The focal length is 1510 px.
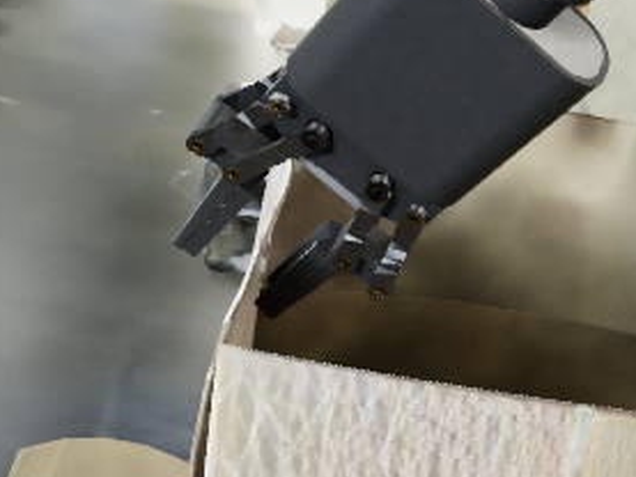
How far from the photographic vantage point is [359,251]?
2.190ft

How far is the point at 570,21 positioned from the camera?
593 mm

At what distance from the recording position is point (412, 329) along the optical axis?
1054mm

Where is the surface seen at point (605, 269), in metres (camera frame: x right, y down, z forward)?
(0.200, 0.021, 1.041)

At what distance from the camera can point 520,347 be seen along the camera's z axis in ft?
3.452

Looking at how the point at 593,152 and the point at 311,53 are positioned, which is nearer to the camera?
the point at 311,53

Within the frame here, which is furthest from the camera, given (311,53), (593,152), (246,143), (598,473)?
(593,152)

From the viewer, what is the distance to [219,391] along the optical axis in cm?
57.2

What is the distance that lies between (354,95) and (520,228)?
45.5 centimetres

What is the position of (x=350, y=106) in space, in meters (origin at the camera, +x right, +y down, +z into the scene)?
(0.013, -0.053, 0.615)

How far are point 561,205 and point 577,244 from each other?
0.097ft

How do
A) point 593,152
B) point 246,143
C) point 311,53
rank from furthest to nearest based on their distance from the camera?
point 593,152 → point 246,143 → point 311,53

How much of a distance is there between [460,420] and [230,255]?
93.7cm

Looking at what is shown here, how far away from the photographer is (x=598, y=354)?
1047 mm

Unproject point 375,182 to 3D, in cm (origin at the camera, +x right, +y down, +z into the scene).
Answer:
(2.4, -2.4, 63.8)

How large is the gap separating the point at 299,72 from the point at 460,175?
0.255 feet

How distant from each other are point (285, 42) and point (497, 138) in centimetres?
201.0

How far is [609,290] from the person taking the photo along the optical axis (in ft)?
3.418

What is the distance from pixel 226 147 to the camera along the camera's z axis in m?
0.662

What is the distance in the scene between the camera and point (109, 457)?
3.453 feet

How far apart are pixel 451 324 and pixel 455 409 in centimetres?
48.9
